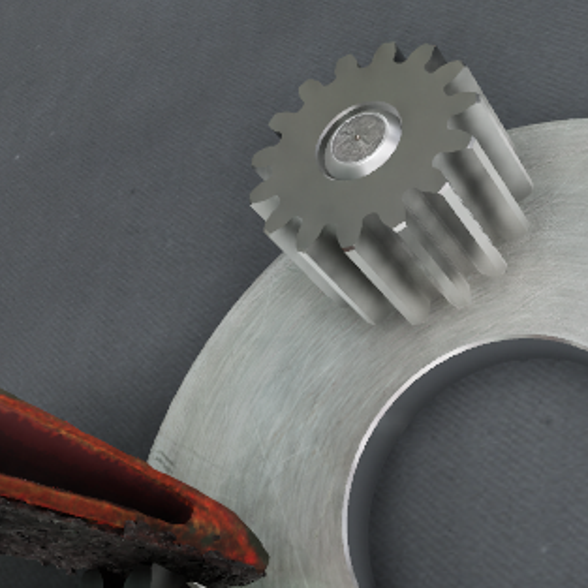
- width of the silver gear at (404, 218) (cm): 4
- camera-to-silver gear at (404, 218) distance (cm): 15
